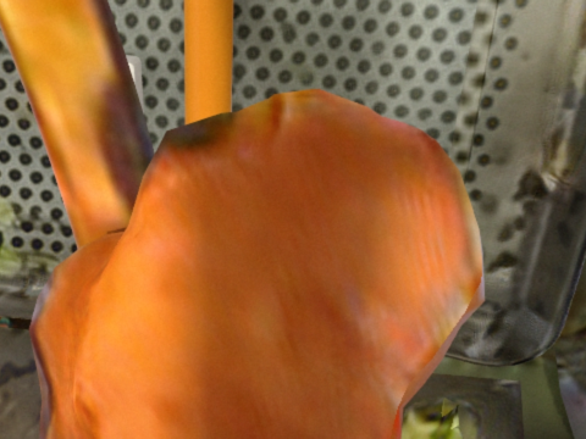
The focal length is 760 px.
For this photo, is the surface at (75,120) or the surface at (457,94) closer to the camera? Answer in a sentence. In the depth comparison of the surface at (75,120) and the surface at (457,94), the closer one is the surface at (75,120).
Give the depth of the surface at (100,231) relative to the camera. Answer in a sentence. The range from the camera to the surface at (100,231) is 9.0cm.
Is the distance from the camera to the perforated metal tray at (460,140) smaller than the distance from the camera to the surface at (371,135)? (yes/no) no
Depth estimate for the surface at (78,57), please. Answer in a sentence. The surface at (78,57) has a depth from the camera of 8.3cm.
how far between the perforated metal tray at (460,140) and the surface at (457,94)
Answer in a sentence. A string stretched from the perforated metal tray at (460,140) to the surface at (457,94) would measure 2.2cm.
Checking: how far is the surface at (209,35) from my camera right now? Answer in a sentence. The distance from the camera to the surface at (209,35) is 31.6cm.
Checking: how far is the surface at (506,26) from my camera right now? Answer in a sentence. From where the picture was taken, the surface at (506,26) is about 32.6cm away.
